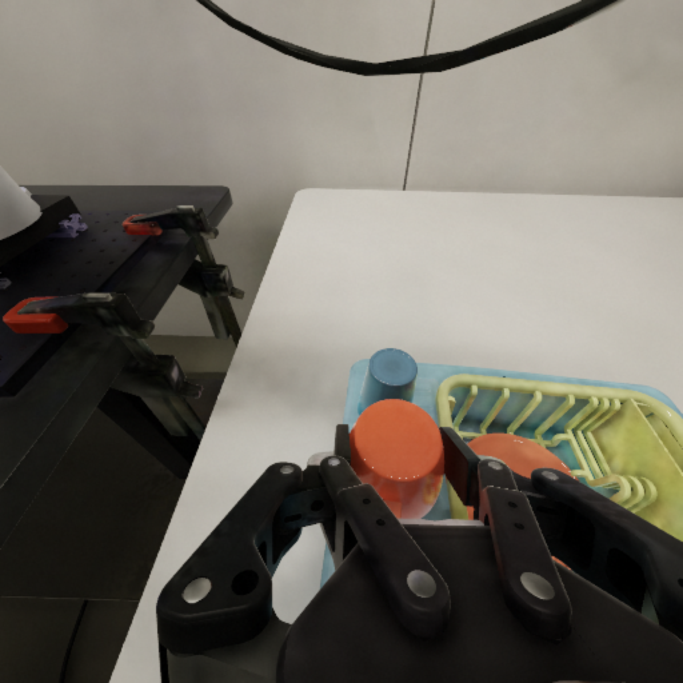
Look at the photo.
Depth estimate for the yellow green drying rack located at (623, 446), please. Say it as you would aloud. nine inches
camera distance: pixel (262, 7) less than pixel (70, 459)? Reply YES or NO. YES
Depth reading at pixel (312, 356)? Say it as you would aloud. fifteen inches
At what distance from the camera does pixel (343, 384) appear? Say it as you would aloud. fourteen inches
